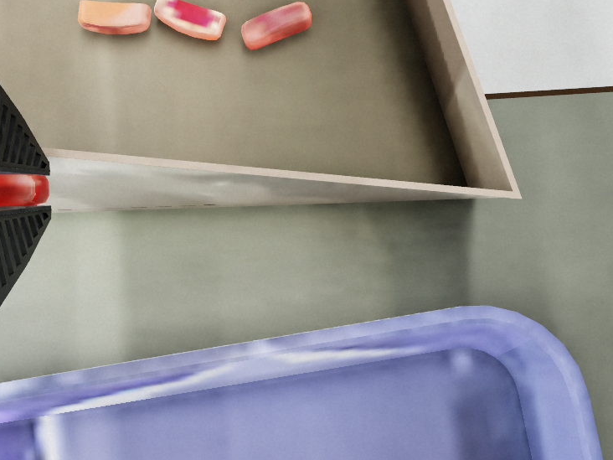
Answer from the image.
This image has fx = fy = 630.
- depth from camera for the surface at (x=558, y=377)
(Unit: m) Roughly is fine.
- Around 0.26 meters
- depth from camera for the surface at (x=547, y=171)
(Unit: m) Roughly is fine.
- Around 0.30 meters
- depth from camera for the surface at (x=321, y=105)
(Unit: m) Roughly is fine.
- Around 0.29 meters
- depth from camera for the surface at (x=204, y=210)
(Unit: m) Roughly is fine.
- Around 0.29 meters
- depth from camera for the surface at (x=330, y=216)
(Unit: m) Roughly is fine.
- Around 0.29 meters
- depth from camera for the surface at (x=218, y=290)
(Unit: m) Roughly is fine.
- Around 0.29 meters
